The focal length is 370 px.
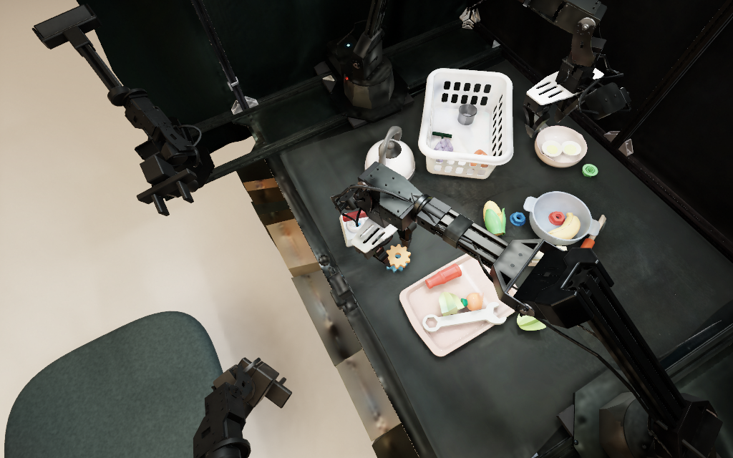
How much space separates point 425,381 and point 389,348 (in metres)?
0.090

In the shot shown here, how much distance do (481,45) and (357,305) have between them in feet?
2.875

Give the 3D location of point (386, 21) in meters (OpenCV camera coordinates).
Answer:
(0.058, -0.589, 1.042)

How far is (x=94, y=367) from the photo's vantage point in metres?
0.973

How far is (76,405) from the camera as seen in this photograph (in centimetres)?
93.0

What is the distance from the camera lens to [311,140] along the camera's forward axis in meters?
0.966

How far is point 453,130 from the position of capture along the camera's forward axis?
0.953 meters

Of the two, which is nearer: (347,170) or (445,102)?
(347,170)

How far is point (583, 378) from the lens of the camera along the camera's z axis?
67.4 centimetres

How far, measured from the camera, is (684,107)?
73.3 cm

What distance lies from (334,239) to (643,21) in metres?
0.767

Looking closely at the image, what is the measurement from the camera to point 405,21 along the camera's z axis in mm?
1062

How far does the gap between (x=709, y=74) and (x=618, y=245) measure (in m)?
0.349

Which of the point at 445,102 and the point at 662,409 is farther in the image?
the point at 445,102

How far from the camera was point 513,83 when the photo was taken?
1028mm

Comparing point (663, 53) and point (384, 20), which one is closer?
point (663, 53)

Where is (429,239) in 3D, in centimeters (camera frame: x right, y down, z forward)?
(14.0, 2.3, 81.8)
